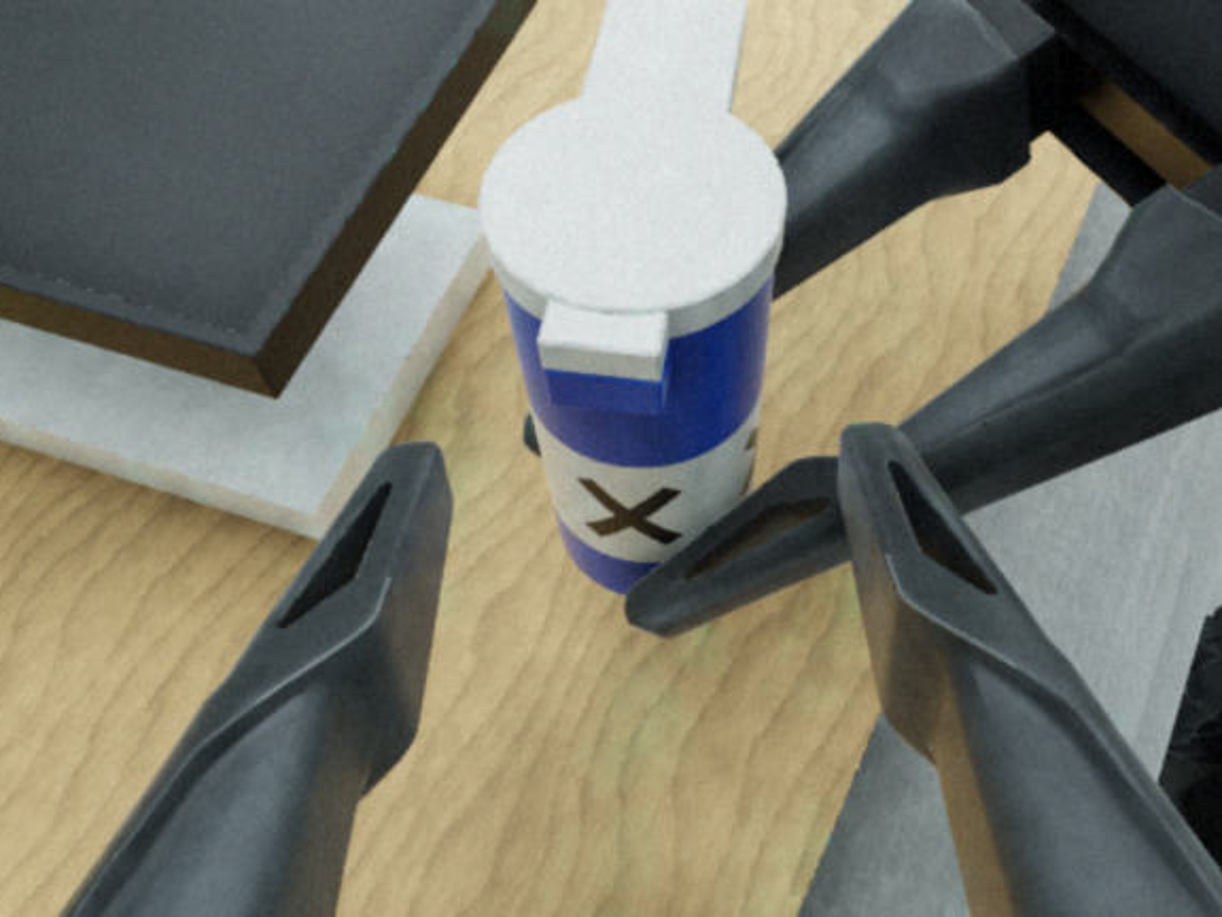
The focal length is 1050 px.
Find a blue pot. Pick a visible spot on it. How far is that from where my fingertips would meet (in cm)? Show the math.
Where the fingertips would meet: at (654, 437), depth ≈ 9.7 cm
Blue pot: at (648, 192), depth ≈ 9.2 cm
Forward = object depth − fingertip depth = 9.2 − 9.7 = -0.5 cm
Right of the fingertips ≈ 0.0 cm
Down from the fingertips ≈ -2.1 cm
Distance = √(forward² + right² + down²) = √((-0.5)² + 0.0² + (-2.1)²) = 2.2 cm
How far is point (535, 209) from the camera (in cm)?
9.0
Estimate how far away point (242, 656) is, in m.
0.074
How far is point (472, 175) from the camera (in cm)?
23.6
